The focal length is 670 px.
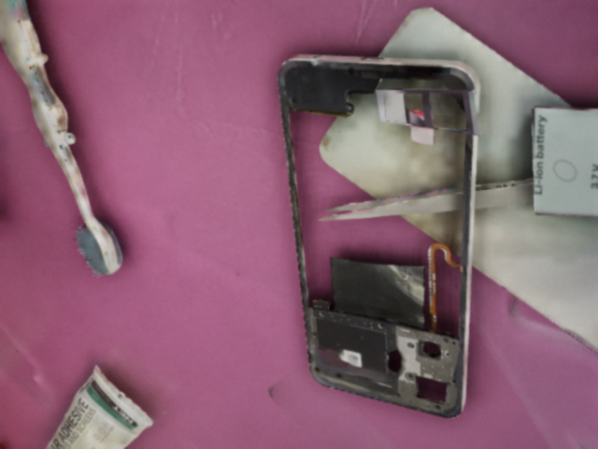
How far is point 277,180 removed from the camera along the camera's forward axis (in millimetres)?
289

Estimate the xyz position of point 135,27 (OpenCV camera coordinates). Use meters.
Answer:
(-0.067, -0.081, 0.274)

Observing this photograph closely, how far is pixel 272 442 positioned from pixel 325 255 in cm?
14.0

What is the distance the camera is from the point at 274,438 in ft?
1.245

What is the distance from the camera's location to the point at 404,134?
0.257 m

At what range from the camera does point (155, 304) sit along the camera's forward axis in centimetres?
35.6

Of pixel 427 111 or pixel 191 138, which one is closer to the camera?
pixel 427 111

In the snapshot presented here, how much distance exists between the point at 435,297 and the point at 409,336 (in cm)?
2.1

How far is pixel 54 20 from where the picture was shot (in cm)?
28.6

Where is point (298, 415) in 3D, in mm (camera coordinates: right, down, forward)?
(0, 104, 363)

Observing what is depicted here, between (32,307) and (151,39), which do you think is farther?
(32,307)

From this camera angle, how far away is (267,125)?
0.277 meters

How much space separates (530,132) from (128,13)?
6.47 inches

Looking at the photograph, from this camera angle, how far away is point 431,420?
33.1 cm

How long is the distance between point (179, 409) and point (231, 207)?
0.153 m

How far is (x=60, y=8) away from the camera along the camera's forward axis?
282mm

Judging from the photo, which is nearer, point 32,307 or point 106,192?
point 106,192
